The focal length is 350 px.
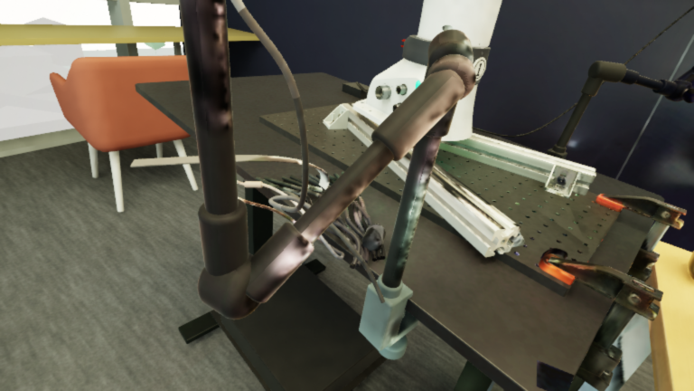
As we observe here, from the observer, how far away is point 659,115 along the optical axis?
5.383ft

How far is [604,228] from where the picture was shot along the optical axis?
0.497 m

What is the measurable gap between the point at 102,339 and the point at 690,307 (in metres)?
1.522

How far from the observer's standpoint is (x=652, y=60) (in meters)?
1.585

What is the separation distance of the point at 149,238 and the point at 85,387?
0.721m

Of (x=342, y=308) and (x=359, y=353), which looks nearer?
(x=359, y=353)

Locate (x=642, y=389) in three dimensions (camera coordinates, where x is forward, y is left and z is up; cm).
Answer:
(124.9, -106.0, -69.4)

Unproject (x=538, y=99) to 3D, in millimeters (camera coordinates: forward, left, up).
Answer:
(1885, -1033, 520)

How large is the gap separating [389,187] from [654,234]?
410 mm

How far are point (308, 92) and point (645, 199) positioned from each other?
30.50 inches

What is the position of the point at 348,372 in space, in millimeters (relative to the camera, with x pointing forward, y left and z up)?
(1046, -4, -530)

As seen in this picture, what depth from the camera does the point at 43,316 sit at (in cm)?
121.7

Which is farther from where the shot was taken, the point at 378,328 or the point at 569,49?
the point at 569,49

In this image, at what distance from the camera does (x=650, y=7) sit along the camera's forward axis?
1529 millimetres

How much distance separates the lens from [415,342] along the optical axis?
130.7cm

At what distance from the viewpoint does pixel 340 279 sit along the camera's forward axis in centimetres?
155.0

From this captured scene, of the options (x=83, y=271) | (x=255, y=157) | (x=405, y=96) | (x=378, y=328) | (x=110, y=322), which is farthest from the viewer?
(x=83, y=271)

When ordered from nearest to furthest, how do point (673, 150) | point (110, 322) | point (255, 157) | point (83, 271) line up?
point (255, 157) < point (110, 322) < point (83, 271) < point (673, 150)

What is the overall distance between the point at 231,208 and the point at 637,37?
2102mm

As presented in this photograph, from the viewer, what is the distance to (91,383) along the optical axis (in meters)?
1.044

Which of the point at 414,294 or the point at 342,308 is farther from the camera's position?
the point at 342,308

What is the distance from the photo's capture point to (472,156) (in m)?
0.657

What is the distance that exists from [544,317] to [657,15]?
1883 millimetres
